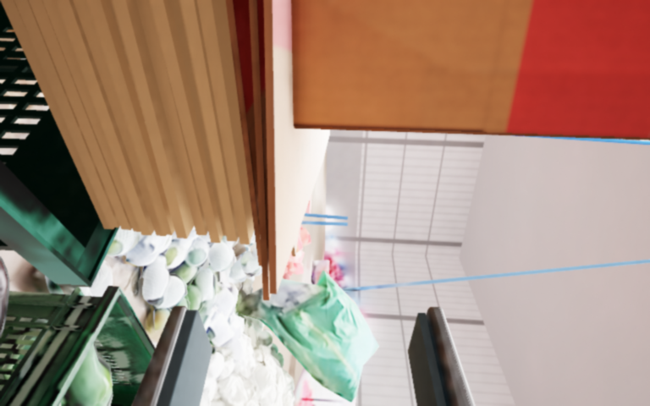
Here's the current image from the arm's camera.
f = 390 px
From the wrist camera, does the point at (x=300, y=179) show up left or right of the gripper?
Left

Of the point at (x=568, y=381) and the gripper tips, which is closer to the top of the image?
The gripper tips

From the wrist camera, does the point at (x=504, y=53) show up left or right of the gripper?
Right

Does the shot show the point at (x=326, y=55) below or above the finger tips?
Above

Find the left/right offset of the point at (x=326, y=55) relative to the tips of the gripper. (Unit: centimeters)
Right 0.5 centimetres

